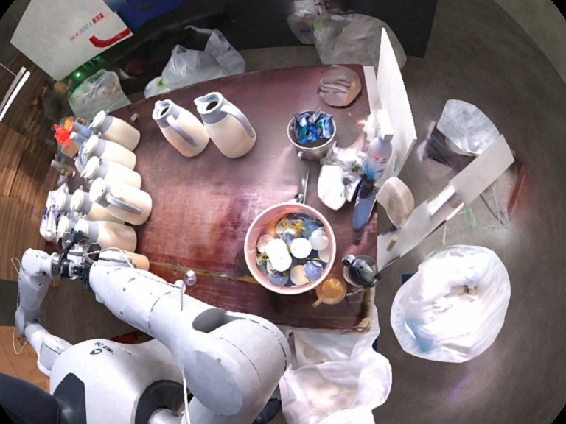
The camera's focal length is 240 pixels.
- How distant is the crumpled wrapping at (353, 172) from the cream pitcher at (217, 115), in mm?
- 431 millimeters
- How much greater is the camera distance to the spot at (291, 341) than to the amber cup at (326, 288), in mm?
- 209 millimeters
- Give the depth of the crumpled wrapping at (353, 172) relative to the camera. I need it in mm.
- 666 millimeters
